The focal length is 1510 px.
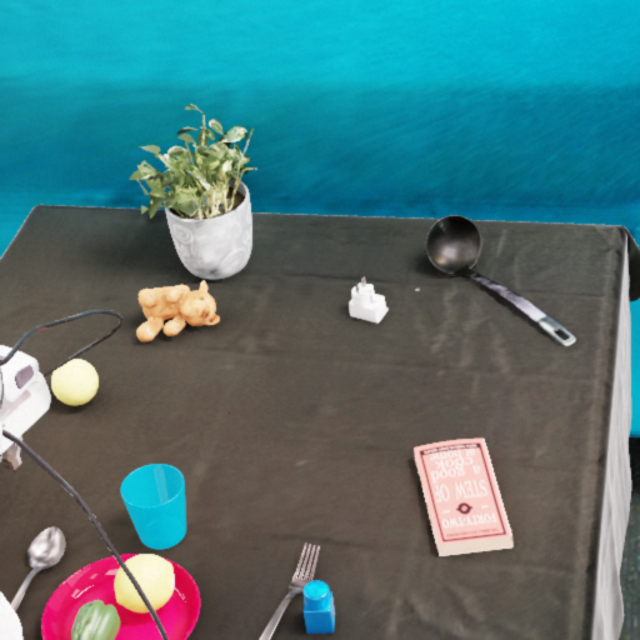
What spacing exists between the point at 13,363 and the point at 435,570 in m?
0.552

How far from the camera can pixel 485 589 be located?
174.5cm

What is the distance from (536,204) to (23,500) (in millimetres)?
922

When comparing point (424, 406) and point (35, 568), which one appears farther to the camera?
point (424, 406)

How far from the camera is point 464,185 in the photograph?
7.686 feet

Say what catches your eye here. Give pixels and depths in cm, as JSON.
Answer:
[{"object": "red book", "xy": [480, 511], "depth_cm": 181.9}, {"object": "silver spoon", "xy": [41, 558], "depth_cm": 185.9}, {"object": "blue cup", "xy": [141, 490], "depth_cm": 186.2}, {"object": "green plant", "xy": [224, 203], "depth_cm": 221.7}, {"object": "orange toy bear", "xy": [199, 301], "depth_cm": 218.7}, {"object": "black ladle", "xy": [450, 239], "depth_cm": 228.1}]

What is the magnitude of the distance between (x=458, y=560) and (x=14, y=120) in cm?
108.9

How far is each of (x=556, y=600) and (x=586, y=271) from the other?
0.650 metres

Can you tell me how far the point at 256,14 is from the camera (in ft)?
7.133

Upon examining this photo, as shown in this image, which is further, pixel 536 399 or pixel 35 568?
pixel 536 399

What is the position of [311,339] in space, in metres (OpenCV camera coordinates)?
(-0.012, 0.028, 2.162)

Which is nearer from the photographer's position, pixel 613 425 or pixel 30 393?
pixel 30 393

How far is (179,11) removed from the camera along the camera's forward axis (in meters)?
2.199

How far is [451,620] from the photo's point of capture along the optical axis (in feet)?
5.618

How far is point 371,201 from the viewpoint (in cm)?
241.0

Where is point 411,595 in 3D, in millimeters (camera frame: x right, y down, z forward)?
(107, 320, 1749)

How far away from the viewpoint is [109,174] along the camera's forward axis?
247.3 cm

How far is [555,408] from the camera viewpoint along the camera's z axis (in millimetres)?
1987
